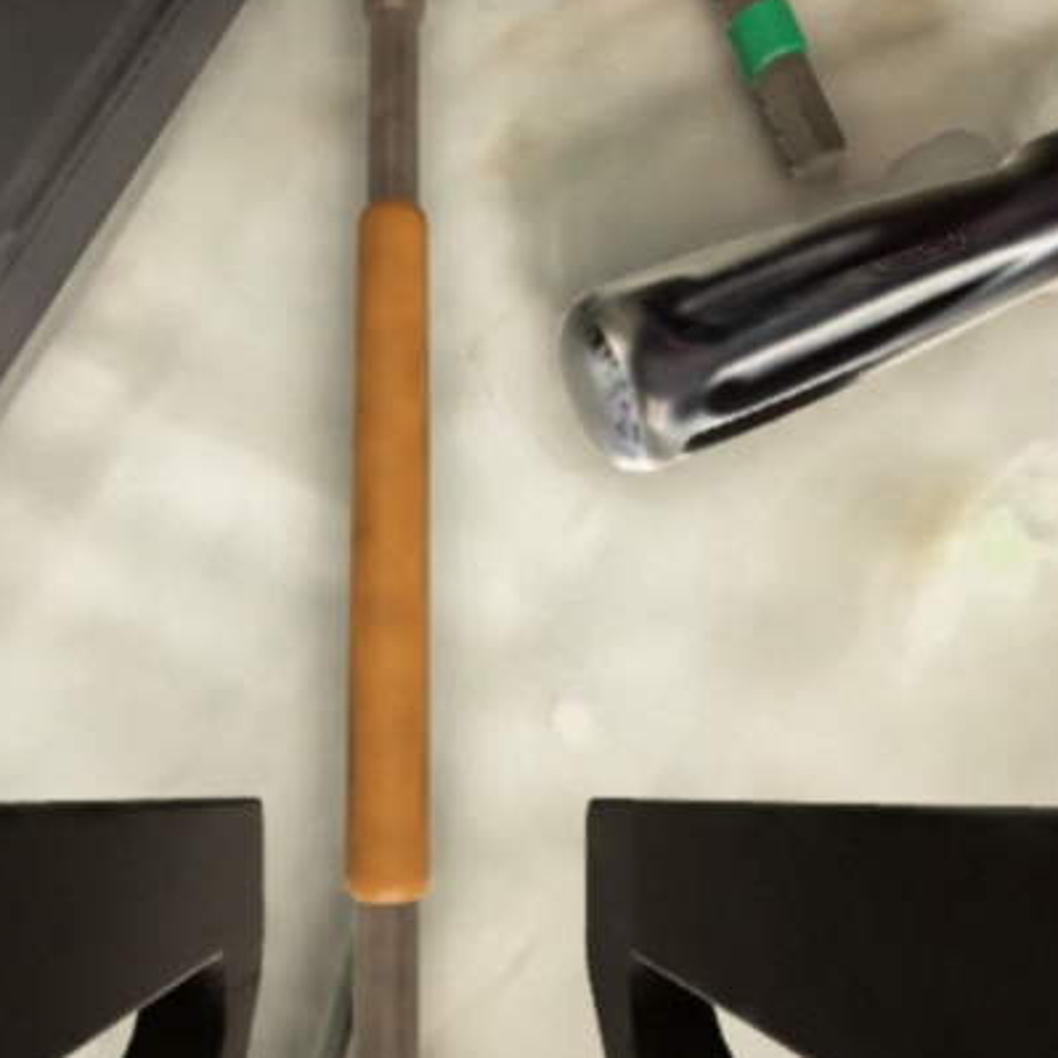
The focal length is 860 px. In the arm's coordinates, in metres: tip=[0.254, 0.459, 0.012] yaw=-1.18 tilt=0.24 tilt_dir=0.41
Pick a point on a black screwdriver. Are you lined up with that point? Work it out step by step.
Black screwdriver: at (998, 229)
Where the gripper would land: (422, 814)
Gap right in the picture ≈ 0.078 m
Gap up in the picture ≈ 0.075 m
Picture right, in the arm's axes = (cos(yaw), sin(yaw)) = (cos(-1.18), sin(-1.18)) = (0.381, -0.925)
Picture up, in the arm's axes = (-sin(yaw), cos(yaw)) = (0.925, 0.381)
Move = gap right × picture right + gap up × picture up = 0.078 × (0.381, -0.925) + 0.075 × (0.925, 0.381) = (0.099, -0.044) m
Goal = tip + move = (0.254, 0.459) + (0.099, -0.044) = (0.353, 0.415) m
Distance to move = √(0.099² + (-0.044)²) = 0.108 m
Lined up (within 0.02 m)? 0.108 ≥ 0.02, so no
